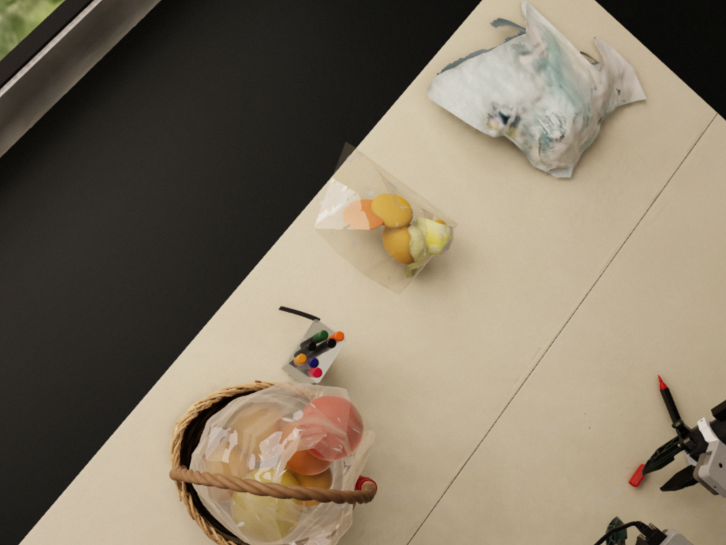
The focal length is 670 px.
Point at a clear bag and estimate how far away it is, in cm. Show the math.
Location: (372, 209)
Edge pixels: (328, 187), (428, 261)
Size in pixels = √((428 - 328)² + (261 - 187)²) = 124 px
Physical size ≈ 17.1 cm
Distance from the camera = focal length × physical size / size in pixels = 670 × 17.1 / 124 = 92.4 cm
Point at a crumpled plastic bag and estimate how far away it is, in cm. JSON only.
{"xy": [528, 73], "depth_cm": 97.4}
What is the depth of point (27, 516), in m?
1.590
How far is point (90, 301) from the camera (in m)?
1.667
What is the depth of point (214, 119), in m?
1.771
